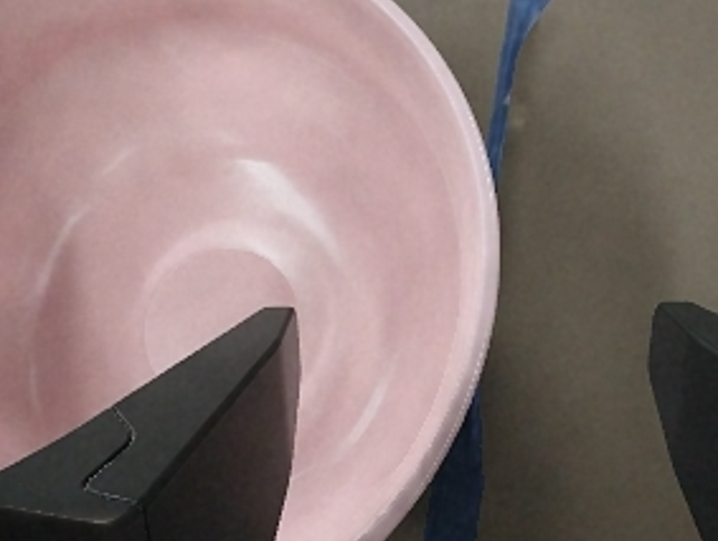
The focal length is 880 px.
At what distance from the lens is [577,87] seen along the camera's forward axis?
192 millimetres

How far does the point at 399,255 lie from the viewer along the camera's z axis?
0.175 meters

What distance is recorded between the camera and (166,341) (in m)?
0.188

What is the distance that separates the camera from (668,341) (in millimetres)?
104

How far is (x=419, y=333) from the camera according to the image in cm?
16.6

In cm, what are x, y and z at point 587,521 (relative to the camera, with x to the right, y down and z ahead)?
(4.4, 4.9, 16.8)

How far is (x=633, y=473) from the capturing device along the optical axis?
0.169 m

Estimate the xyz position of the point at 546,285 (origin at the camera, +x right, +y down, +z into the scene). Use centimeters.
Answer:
(3.9, 0.3, 18.2)

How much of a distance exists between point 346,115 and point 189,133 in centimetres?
3.8

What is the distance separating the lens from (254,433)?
0.293 ft

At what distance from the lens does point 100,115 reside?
18.5 cm

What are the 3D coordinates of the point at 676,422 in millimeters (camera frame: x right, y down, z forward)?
(37, 18, 101)

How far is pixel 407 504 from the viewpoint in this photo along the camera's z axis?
11.9 cm
